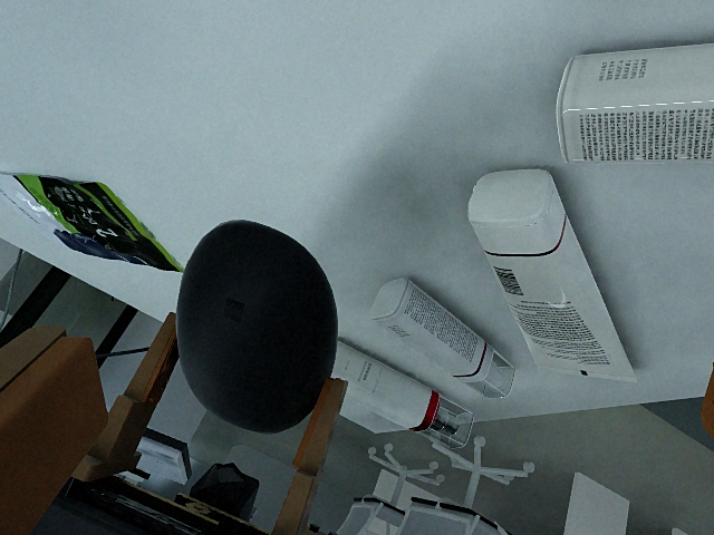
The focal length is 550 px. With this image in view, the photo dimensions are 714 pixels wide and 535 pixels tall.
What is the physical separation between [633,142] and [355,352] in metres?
0.35

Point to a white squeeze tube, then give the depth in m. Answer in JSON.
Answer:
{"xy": [548, 308], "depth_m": 0.269}

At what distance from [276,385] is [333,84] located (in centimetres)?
13.1

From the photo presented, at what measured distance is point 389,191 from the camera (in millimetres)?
288

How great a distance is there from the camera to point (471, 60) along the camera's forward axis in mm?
204

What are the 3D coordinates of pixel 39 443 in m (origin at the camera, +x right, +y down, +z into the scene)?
(-0.031, 0.017, 0.055)

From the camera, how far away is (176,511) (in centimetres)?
21.2

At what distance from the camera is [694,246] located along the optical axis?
9.31 inches

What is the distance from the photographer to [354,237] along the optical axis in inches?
13.43

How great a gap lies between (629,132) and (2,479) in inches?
6.87

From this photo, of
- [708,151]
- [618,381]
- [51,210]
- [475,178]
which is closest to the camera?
[708,151]

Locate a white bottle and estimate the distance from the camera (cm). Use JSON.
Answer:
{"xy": [415, 310], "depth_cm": 34.9}

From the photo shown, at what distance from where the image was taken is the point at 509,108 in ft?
0.70

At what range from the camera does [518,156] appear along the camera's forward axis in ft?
0.77

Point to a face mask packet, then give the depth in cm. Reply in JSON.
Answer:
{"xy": [41, 203], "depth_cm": 47.4}

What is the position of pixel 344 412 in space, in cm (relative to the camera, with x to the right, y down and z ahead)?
(-1.6, 18.7, 71.0)

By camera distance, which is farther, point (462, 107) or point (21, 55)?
point (21, 55)

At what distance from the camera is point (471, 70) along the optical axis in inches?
8.16

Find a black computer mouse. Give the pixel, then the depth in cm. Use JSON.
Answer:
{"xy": [267, 382], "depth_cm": 19.1}

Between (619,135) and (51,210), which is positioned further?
(51,210)

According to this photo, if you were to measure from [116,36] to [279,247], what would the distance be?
0.554ft
